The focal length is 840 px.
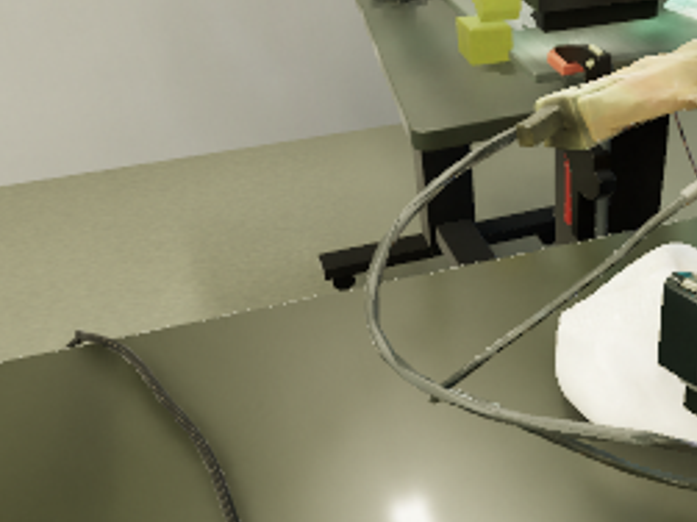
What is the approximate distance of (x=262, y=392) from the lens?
607mm

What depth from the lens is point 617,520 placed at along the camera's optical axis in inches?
17.91

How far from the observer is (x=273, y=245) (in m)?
2.25

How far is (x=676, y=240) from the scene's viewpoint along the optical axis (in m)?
0.70

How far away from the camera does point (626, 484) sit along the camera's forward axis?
1.564 feet

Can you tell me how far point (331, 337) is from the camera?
0.65 meters

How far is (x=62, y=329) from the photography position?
2054 mm

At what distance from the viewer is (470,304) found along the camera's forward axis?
0.66m

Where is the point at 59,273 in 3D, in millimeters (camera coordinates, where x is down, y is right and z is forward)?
(48, -637, 2258)

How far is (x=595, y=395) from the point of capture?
19.90 inches

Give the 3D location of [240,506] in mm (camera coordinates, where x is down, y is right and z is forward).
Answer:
(147, -59, 520)
